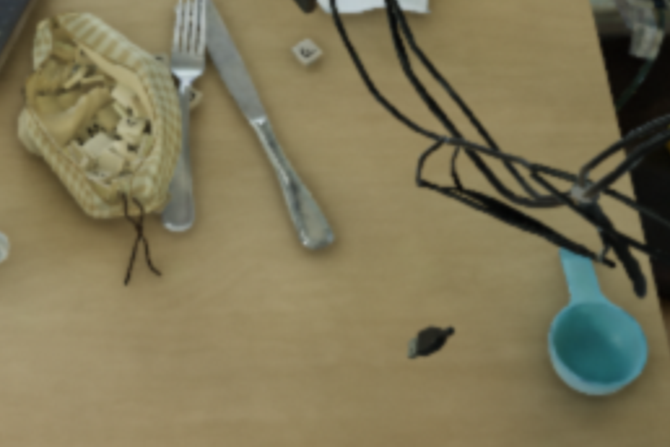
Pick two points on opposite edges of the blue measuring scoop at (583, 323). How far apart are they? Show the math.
Actual size ≈ 5.6 cm
Edge pixels: (549, 350), (610, 304)
Size in the image = √((610 − 549)² + (350 − 304)²) = 76 px
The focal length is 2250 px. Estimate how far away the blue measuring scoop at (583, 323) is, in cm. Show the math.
Depth = focal length × actual size / size in the image = 2250 × 5.6 / 76 = 165.8 cm
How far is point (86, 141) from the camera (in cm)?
174.7
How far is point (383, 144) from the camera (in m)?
1.766
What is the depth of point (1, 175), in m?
1.736
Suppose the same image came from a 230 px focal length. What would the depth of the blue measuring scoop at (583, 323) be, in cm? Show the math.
Depth = focal length × actual size / size in the image = 230 × 5.6 / 76 = 16.9 cm
